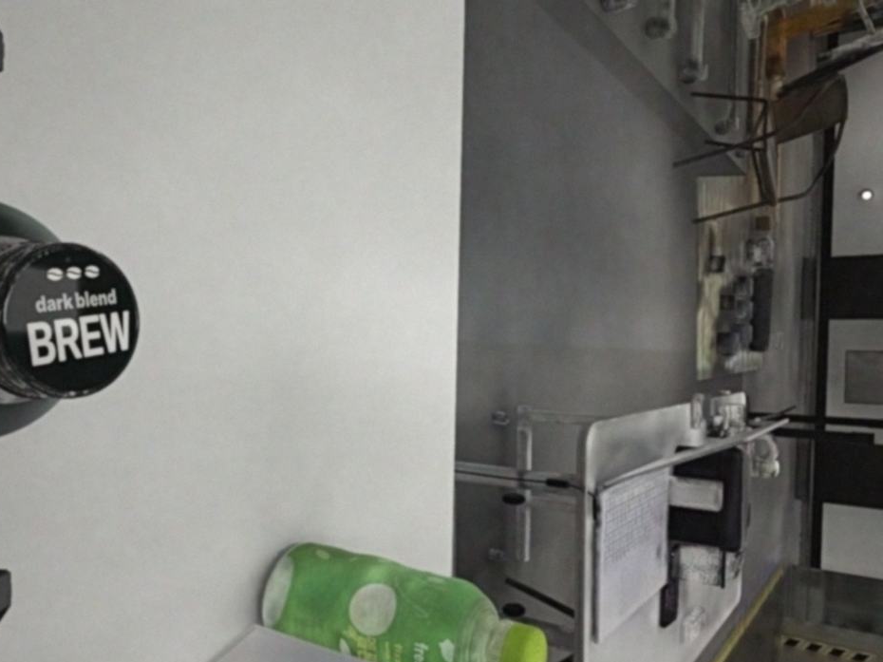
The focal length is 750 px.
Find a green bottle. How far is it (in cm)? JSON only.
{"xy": [390, 609], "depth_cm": 37.1}
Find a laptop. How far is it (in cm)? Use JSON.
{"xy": [635, 560], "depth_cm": 128.8}
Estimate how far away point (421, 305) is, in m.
0.55
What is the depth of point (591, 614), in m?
1.16
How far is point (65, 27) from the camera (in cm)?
31.3
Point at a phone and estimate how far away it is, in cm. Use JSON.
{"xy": [666, 612], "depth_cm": 145.3}
